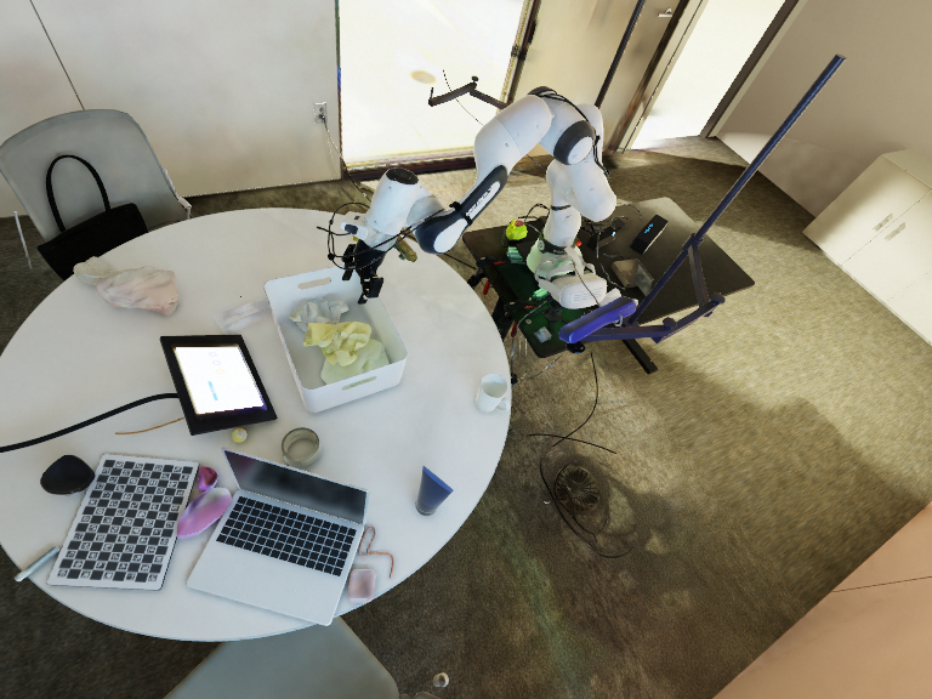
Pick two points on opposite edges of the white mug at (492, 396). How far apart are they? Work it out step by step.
True span ≈ 10.7 cm
Endpoints: (491, 373), (493, 410)
Span in pixels = sqrt((493 - 491)^2 + (410 - 373)^2) = 37 px
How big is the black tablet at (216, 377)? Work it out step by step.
True span ≈ 21.6 cm
Endpoints: (176, 391), (254, 366)
Span in pixels = sqrt((254 - 176)^2 + (391 - 366)^2) = 82 px
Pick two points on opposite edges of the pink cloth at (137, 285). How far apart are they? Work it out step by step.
True span ≈ 11.1 cm
Endpoints: (134, 306), (141, 268)
Span in pixels = sqrt((141 - 134)^2 + (306 - 268)^2) = 39 px
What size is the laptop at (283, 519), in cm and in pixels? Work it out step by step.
True span ≈ 31.1 cm
Endpoints: (259, 606), (298, 469)
Span in pixels = sqrt((298 - 259)^2 + (606 - 469)^2) = 142 px
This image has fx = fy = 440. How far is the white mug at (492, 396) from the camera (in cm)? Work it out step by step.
Depth = focal length * true span / span in pixels = 440 * 10.7 / 37 = 127.2 cm
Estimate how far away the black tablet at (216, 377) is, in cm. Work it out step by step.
Depth = focal length * true span / span in pixels = 440 * 21.6 / 82 = 115.9 cm
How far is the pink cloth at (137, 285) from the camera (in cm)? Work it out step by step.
Depth = focal length * true span / span in pixels = 440 * 11.1 / 39 = 125.2 cm
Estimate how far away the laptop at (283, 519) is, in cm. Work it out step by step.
Depth = focal length * true span / span in pixels = 440 * 31.1 / 142 = 96.4 cm
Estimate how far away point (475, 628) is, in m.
1.64
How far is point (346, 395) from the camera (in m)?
1.21
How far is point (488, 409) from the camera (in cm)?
131.6
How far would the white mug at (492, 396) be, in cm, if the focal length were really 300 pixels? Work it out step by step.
Depth = focal length * true span / span in pixels = 300 * 10.7 / 37 = 86.8 cm
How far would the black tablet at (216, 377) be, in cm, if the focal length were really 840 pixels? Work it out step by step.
Depth = focal length * true span / span in pixels = 840 * 21.6 / 82 = 221.3 cm
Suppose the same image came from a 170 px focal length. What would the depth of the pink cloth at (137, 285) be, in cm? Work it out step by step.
Depth = focal length * true span / span in pixels = 170 * 11.1 / 39 = 48.4 cm
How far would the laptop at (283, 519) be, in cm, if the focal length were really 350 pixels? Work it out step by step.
Depth = focal length * true span / span in pixels = 350 * 31.1 / 142 = 76.7 cm
